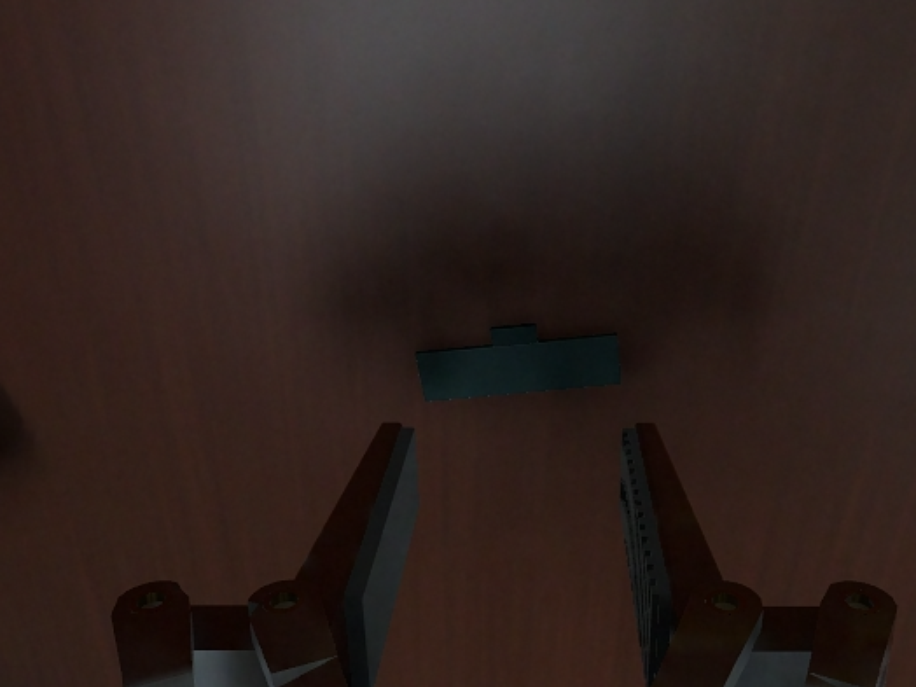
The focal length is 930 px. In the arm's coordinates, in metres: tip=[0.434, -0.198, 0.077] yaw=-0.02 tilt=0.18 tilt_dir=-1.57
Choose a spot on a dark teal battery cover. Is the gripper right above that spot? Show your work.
Dark teal battery cover: at (486, 369)
Going straight down, the gripper lands at: (522, 363)
Gap right in the picture ≈ -0.010 m
Gap up in the picture ≈ -0.002 m
Picture right, in the arm's axes = (cos(yaw), sin(yaw)) = (cos(-0.02), sin(-0.02)) = (1.000, -0.020)
Picture up, in the arm's axes = (-sin(yaw), cos(yaw)) = (0.020, 1.000)
Move = gap right × picture right + gap up × picture up = -0.010 × (1.000, -0.020) + (-0.002) × (0.020, 1.000) = (-0.010, -0.002) m
Goal = tip + move = (0.434, -0.198) + (-0.010, -0.002) = (0.424, -0.200) m
Distance to move = √((-0.010)² + (-0.002)²) = 0.010 m
Lined up (within 0.02 m)? 0.010 < 0.02, so yes
